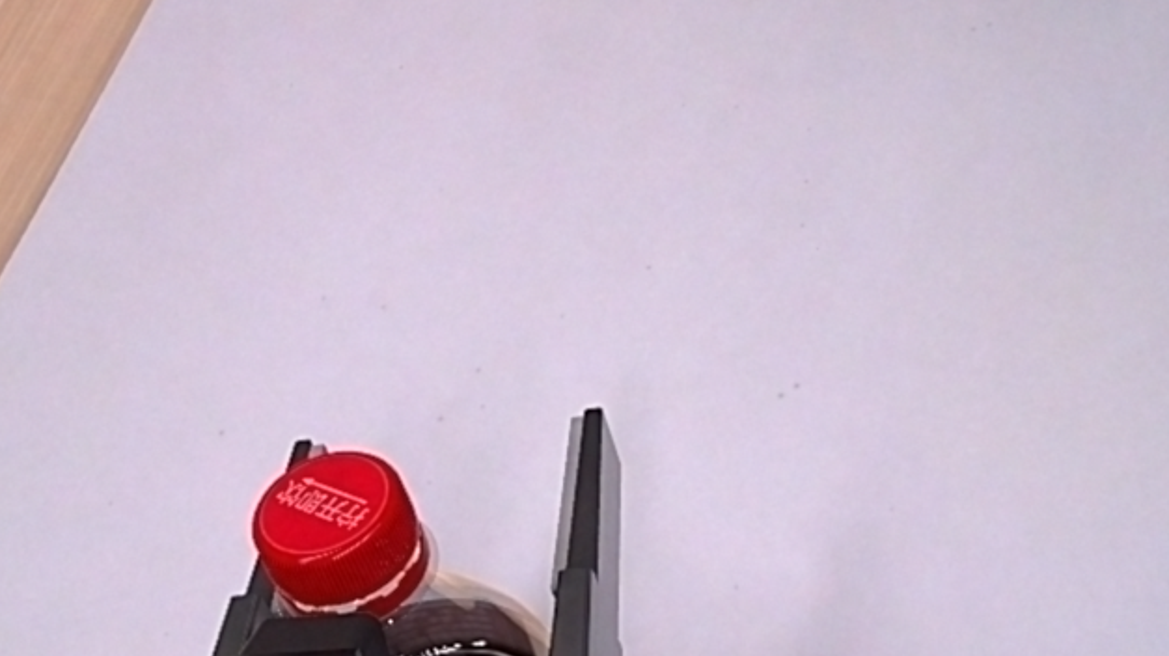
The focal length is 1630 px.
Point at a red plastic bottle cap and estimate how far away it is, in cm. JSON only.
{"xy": [351, 535], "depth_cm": 29.1}
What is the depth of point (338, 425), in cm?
50.2
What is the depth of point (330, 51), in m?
0.568
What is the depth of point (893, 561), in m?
0.433
